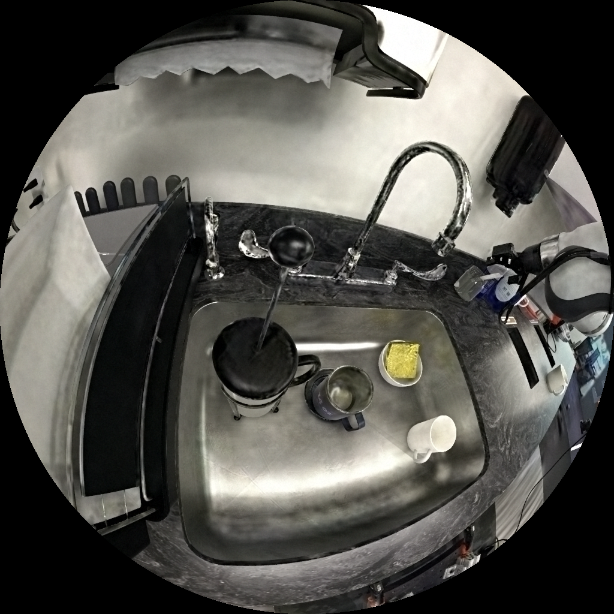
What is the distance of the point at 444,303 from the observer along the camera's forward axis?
463mm

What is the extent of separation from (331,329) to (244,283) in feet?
0.688

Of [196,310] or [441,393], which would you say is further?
[441,393]

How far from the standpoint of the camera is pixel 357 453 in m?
0.349

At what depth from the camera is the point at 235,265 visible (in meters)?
0.376

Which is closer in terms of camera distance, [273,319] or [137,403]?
[137,403]

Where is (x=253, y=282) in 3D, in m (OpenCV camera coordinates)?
(-0.094, -0.042, 0.360)

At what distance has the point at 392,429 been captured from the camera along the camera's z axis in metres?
0.392

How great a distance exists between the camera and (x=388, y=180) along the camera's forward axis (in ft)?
0.795

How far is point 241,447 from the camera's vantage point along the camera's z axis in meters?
0.313

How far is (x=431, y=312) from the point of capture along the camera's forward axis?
449 millimetres

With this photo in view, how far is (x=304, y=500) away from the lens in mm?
272

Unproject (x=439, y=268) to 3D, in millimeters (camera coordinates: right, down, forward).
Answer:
(262, -77, 359)

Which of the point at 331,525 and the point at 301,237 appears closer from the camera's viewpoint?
the point at 301,237

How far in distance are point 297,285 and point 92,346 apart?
321mm

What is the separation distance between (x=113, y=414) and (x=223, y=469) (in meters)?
0.276

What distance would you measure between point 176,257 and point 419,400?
1.927ft
